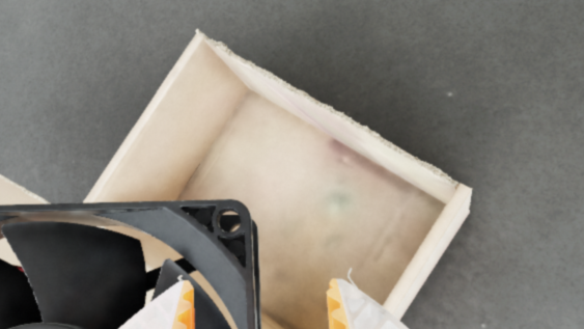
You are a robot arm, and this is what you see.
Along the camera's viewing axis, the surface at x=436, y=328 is 33.5 centimeters out.
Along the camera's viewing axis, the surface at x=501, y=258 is 33.4 centimeters out.
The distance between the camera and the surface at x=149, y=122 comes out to 32.1 centimeters.
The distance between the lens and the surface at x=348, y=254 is 35.4 centimeters.
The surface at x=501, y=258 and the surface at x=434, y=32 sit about 14.9 centimeters from each other.
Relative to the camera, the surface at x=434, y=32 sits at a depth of 37.4 centimeters.
